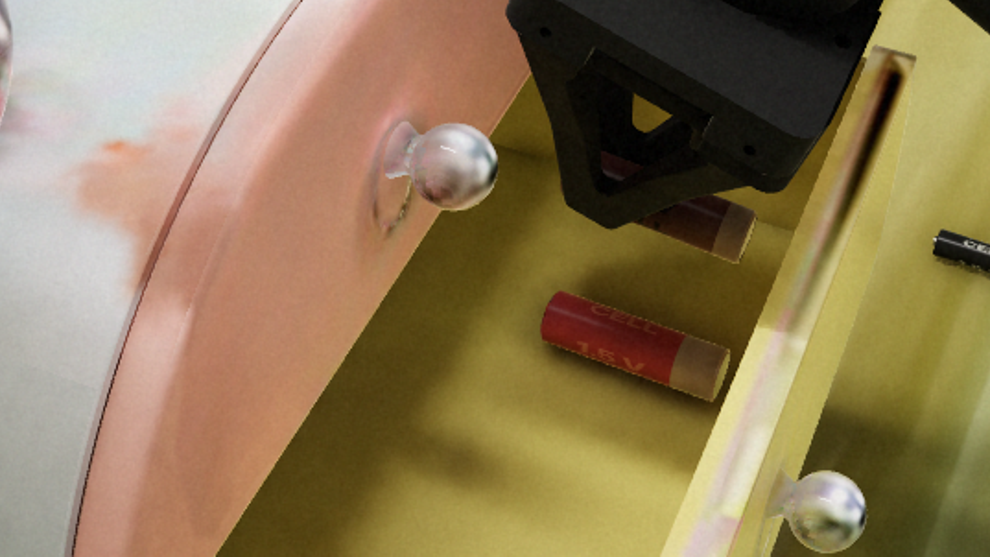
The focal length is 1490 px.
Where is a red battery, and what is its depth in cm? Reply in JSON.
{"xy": [681, 366], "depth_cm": 38.5}
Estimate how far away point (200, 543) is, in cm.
26.7
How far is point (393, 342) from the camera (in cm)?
40.2
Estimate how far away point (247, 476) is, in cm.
27.8
